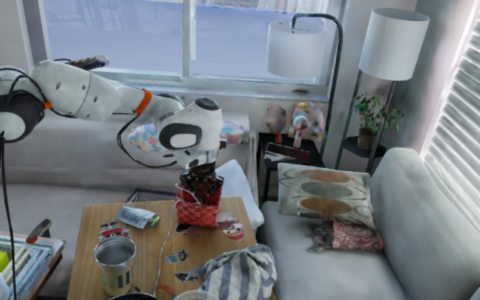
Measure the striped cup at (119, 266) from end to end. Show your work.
True size ≈ 14.1 cm
Opposite edges: (109, 236), (127, 291)
Apparent size = √((127 - 109)² + (291 - 236)²) = 58 px
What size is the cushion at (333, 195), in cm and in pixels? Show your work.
True size ≈ 45.8 cm
Opposite edges: (278, 189), (370, 200)
Apparent size = √((370 - 278)² + (200 - 189)²) = 93 px
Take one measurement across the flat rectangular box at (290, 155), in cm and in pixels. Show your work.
True size ≈ 25.7 cm
Opposite edges: (265, 150), (309, 160)
Apparent size = √((309 - 265)² + (160 - 150)²) = 45 px
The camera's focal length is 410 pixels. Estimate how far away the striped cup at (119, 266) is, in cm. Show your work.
Depth = focal length · true size / apparent size = 410 · 14.1 / 58 = 99.7 cm
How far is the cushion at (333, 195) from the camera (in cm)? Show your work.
Depth = focal length · true size / apparent size = 410 · 45.8 / 93 = 201.9 cm
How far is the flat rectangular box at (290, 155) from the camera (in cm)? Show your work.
Depth = focal length · true size / apparent size = 410 · 25.7 / 45 = 234.2 cm
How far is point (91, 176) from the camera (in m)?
2.419
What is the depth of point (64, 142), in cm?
233.5
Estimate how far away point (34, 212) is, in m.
2.126
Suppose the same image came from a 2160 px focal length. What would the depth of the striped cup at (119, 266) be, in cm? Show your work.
Depth = focal length · true size / apparent size = 2160 · 14.1 / 58 = 525.1 cm
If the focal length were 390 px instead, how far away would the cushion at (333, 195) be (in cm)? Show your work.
Depth = focal length · true size / apparent size = 390 · 45.8 / 93 = 192.1 cm
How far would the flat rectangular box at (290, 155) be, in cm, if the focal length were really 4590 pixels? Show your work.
Depth = focal length · true size / apparent size = 4590 · 25.7 / 45 = 2621.4 cm
